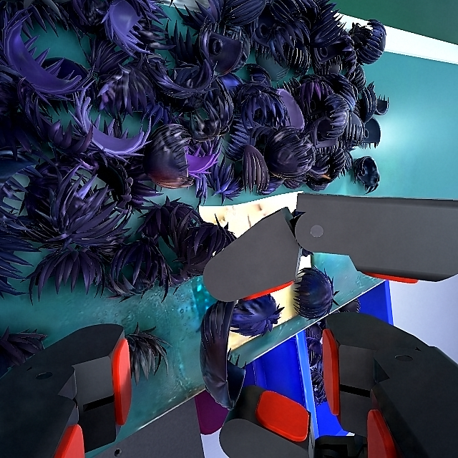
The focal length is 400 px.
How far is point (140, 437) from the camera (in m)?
0.682
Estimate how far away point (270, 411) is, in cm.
22.2
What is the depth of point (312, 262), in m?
0.540
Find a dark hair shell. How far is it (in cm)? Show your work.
Position in the image: (223, 386)
Edges: (216, 302), (228, 409)
Span in pixels = √((228 - 216)² + (409 - 302)²) = 108 px
True span ≈ 5.8 cm
Distance = focal length × true span / span in pixels = 400 × 5.8 / 108 = 21.5 cm
